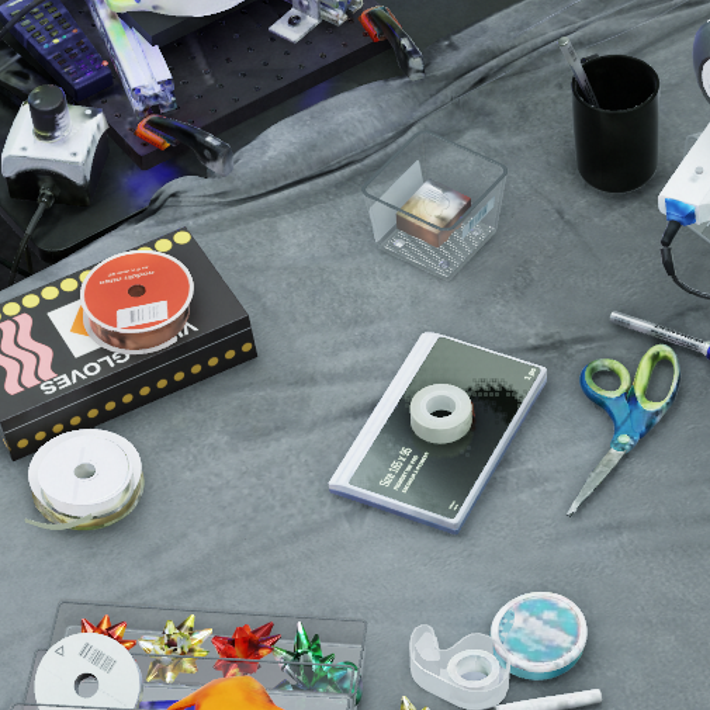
**Is the black glove box seen at (x=23, y=388) less than 2.1 m away from where the picture was taken? (yes/no)**
no

**How far away does the tape roll seen at (x=447, y=401) sit from the point where this was shot?**
The distance from the camera to the tape roll seen at (x=447, y=401) comes out to 2.58 m.

**Where along the depth axis is the clear box seen at (x=402, y=182), counting from the camera?**
By my estimate, the clear box seen at (x=402, y=182) is 2.75 m from the camera.

**how far away is pixel (x=290, y=120) from the camera in this shot**
The z-distance from the camera to pixel (x=290, y=120) is 2.86 m.

**Say the depth of the red ribbon spool seen at (x=124, y=321).**
The depth at the red ribbon spool seen at (x=124, y=321) is 2.60 m.

**Distance of pixel (x=689, y=456) from camera < 1.1 m? (yes/no)**
no

**please estimate depth for pixel (x=511, y=551)**
The estimated depth of pixel (x=511, y=551) from the camera is 2.51 m.

